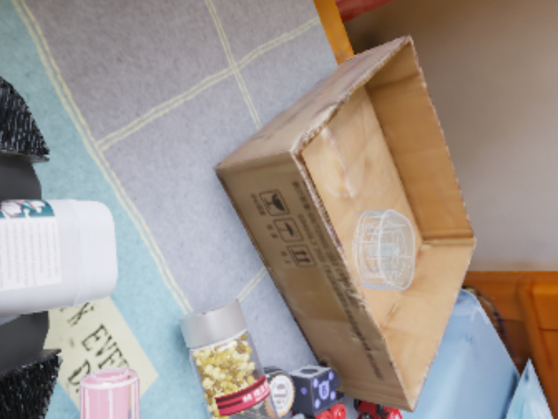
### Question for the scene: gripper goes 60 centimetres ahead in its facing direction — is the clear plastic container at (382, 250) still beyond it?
No

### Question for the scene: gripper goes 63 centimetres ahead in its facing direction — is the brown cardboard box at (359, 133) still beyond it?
No

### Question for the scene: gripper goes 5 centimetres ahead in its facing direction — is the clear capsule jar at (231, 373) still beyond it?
Yes

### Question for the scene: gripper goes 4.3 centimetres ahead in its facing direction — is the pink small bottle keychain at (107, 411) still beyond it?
Yes

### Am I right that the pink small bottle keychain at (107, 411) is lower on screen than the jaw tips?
Yes.

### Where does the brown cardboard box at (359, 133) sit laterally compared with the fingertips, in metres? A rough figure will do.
Maybe 0.20 metres right.

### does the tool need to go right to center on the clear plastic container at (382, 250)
Yes

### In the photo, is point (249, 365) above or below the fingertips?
Point (249, 365) appears below the fingertips in the photo.

